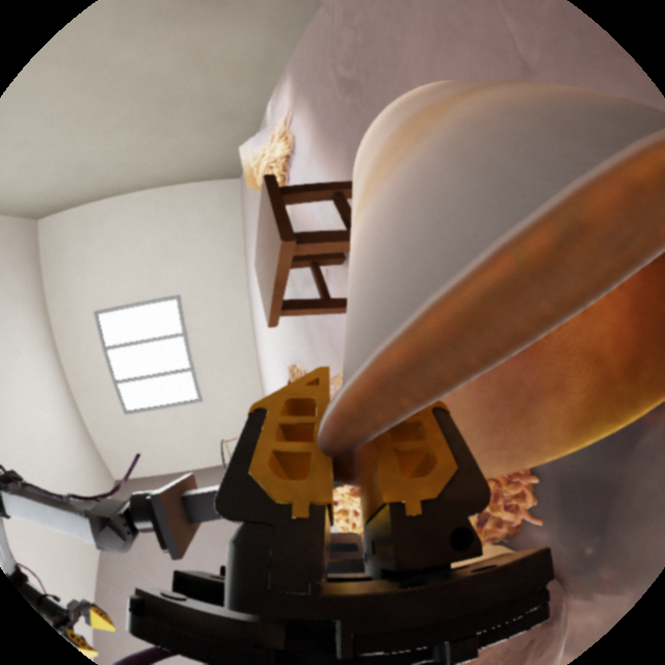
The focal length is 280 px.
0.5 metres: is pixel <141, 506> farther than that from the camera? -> no
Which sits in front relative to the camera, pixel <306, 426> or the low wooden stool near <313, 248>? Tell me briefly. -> It's pixel <306, 426>.
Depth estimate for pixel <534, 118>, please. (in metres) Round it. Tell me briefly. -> The depth is 0.04 metres.
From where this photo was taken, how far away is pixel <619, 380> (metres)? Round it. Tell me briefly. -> Around 0.14 metres.
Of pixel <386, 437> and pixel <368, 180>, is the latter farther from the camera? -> yes
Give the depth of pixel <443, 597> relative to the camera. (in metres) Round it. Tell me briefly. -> 0.03 metres.
